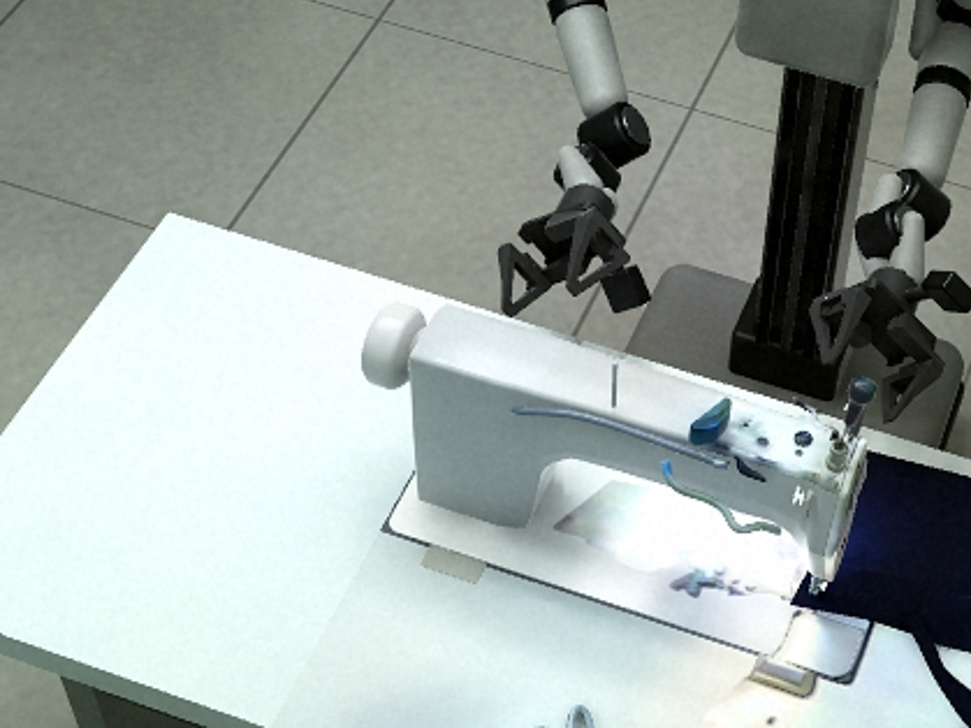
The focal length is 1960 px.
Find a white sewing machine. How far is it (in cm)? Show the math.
Location: (478, 455)
Edges: (410, 399), (854, 506)
Size in the image = sqrt((854 - 410)^2 + (506 - 399)^2) = 457 px
True size: about 42.9 cm
Distance from the camera = focal length * true size / size in the image = 1960 * 42.9 / 457 = 184.0 cm
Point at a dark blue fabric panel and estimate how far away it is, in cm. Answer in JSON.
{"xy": [960, 539], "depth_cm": 195.6}
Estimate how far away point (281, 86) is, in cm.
340.9
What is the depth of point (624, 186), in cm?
330.7
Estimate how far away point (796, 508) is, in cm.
177.1
